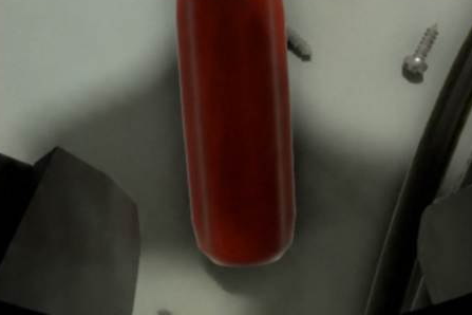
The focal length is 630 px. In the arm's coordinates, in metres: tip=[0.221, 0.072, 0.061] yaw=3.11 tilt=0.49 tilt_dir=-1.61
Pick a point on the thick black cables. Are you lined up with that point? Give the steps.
Thick black cables: pixel (419, 175)
Spot straight below the gripper: (262, 169)
Gap right in the picture ≈ 0.043 m
Gap up in the picture ≈ -0.004 m
Picture right, in the arm's axes = (cos(yaw), sin(yaw)) = (cos(3.11), sin(3.11)) = (-1.000, 0.032)
Picture up, in the arm's axes = (-sin(yaw), cos(yaw)) = (-0.032, -1.000)
Move = gap right · picture right + gap up · picture up = 0.043 · (-1.000, 0.032) + (-0.004) · (-0.032, -1.000) = (-0.043, 0.005) m
New position = tip + move = (0.221, 0.072) + (-0.043, 0.005) = (0.178, 0.077) m
Length of the move = √((-0.043)² + 0.005²) = 0.043 m
Lined up (within 0.02 m)? 0.043 ≥ 0.02, so no
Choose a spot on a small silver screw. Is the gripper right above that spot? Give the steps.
Small silver screw: pixel (290, 35)
Spot straight below the gripper: (262, 169)
Gap right in the picture ≈ 0.009 m
Gap up in the picture ≈ 0.034 m
Picture right, in the arm's axes = (cos(yaw), sin(yaw)) = (cos(3.11), sin(3.11)) = (-1.000, 0.032)
Picture up, in the arm's axes = (-sin(yaw), cos(yaw)) = (-0.032, -1.000)
Move = gap right · picture right + gap up · picture up = 0.009 · (-1.000, 0.032) + 0.034 · (-0.032, -1.000) = (-0.010, -0.034) m
New position = tip + move = (0.221, 0.072) + (-0.010, -0.034) = (0.211, 0.038) m
Length of the move = √((-0.010)² + (-0.034)²) = 0.035 m
Lined up (within 0.02 m)? 0.035 ≥ 0.02, so no
